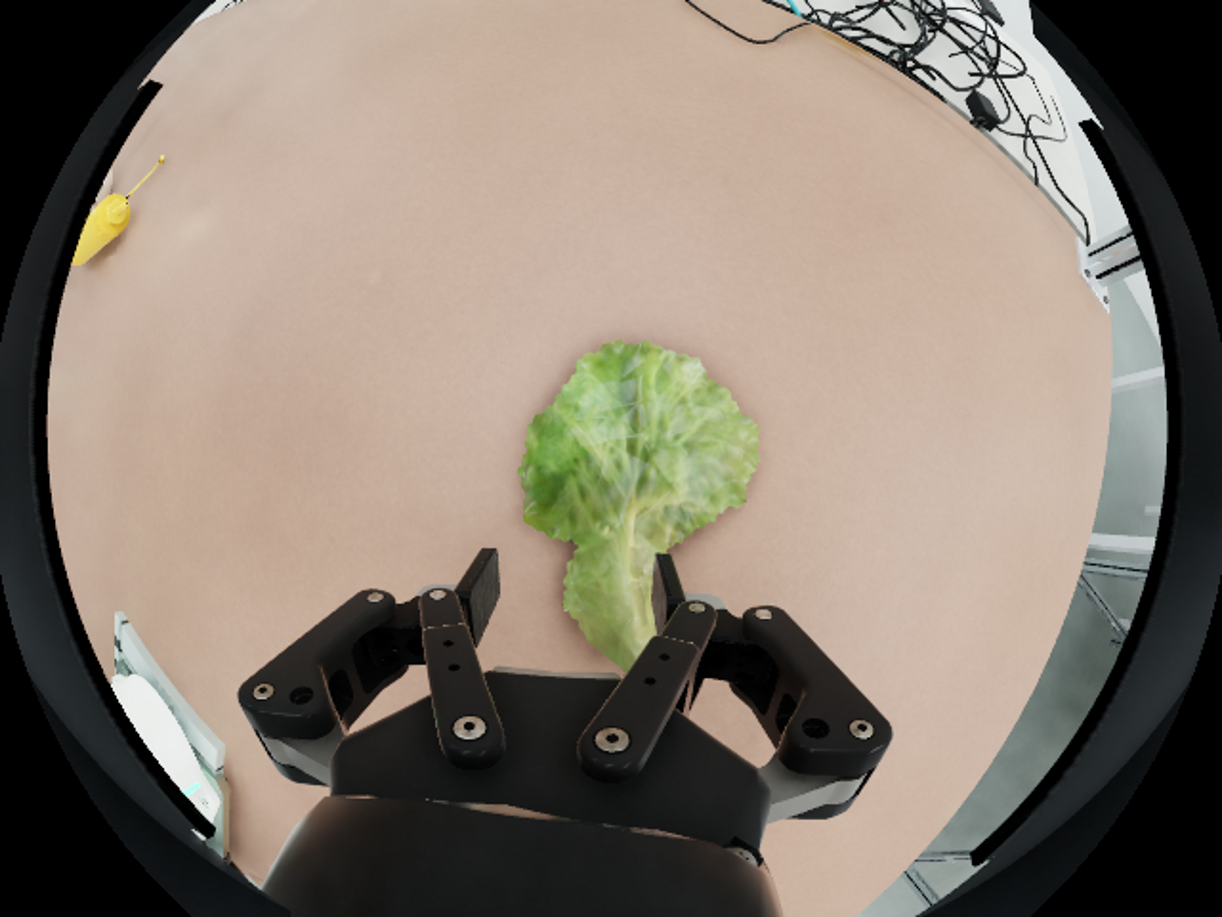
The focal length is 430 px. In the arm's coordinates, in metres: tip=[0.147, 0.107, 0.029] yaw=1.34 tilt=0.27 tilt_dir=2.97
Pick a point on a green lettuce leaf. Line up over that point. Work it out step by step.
Green lettuce leaf: at (632, 488)
Spot straight below the gripper: (583, 550)
Error right in the image ≈ 0.023 m
Error up in the image ≈ 0.032 m
Image right, in the arm's axes = (cos(yaw), sin(yaw)) = (cos(1.34), sin(1.34)) = (0.229, 0.973)
Image up, in the arm's axes = (-sin(yaw), cos(yaw)) = (-0.973, 0.229)
Move = error right × image right + error up × image up = 0.023 × (0.229, 0.973) + 0.032 × (-0.973, 0.229) = (-0.026, 0.030) m
Target = tip + move = (0.147, 0.107) + (-0.026, 0.030) = (0.121, 0.137) m
Distance to move = √((-0.026)² + 0.030²) = 0.040 m
Lined up before moving (within 0.02 m)? 0.040 ≥ 0.02, so no
